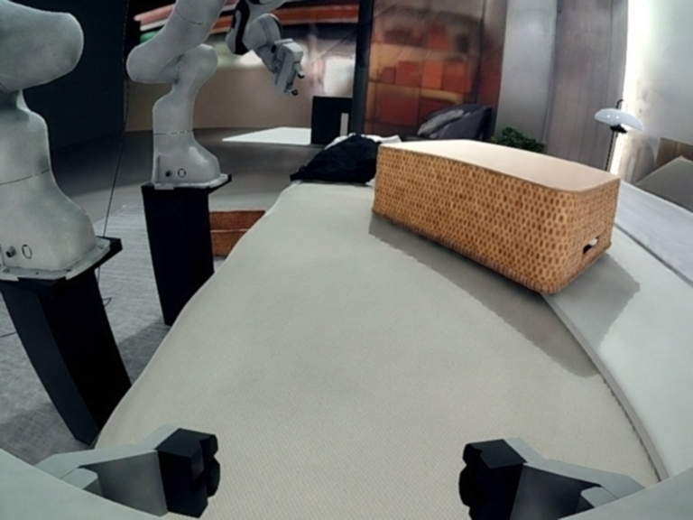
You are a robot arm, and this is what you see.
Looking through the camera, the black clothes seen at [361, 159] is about 889 mm away.
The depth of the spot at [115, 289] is 1184 mm.
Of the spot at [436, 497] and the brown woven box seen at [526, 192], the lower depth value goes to the spot at [436, 497].
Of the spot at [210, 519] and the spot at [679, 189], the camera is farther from the spot at [679, 189].
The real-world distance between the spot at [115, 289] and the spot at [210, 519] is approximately 1308 mm.
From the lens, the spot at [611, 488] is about 42 mm away.
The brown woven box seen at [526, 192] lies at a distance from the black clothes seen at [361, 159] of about 560 mm.
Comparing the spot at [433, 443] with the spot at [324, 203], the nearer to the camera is the spot at [433, 443].
